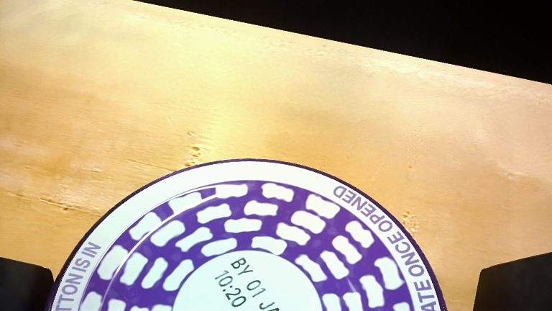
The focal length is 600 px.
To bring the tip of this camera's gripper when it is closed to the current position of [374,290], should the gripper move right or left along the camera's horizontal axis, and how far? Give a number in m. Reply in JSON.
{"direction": "right", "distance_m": 0.018}

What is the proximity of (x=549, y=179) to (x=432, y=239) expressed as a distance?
7.1cm

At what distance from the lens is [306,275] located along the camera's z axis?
0.332ft

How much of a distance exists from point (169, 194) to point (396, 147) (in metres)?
0.20

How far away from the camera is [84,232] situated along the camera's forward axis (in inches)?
10.29

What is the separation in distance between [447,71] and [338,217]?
24.6 cm

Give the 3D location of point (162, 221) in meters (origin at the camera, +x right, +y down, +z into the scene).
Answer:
(-0.020, 0.012, 0.108)

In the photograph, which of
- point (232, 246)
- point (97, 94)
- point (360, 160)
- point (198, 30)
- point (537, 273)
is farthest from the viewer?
point (198, 30)

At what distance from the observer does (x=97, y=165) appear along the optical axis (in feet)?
0.94

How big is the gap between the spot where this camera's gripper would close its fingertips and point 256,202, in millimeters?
16

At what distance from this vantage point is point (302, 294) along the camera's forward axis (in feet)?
0.32

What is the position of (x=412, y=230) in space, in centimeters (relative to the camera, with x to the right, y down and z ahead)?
(6.1, 3.3, 26.6)

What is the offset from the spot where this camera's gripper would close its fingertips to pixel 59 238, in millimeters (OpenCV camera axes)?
(-92, 12, 153)

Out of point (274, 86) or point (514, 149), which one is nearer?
point (514, 149)

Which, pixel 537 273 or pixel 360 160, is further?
pixel 360 160

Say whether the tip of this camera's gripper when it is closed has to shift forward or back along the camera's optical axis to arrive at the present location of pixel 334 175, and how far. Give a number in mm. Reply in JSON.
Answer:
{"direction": "forward", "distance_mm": 179}

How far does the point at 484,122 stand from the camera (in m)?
0.31

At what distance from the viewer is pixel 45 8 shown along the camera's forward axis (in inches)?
14.16

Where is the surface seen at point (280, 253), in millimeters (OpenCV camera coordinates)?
(1, 17, 104)

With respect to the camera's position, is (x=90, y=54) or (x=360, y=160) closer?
(x=360, y=160)

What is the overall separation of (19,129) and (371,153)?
176mm

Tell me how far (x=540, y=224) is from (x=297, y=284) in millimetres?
206

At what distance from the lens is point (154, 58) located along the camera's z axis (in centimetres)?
33.4

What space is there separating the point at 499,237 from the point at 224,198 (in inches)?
7.50

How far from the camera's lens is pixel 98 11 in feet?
1.18

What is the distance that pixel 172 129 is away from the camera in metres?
0.30

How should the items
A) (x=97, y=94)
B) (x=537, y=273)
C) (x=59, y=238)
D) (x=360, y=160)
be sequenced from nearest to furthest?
(x=537, y=273)
(x=59, y=238)
(x=360, y=160)
(x=97, y=94)
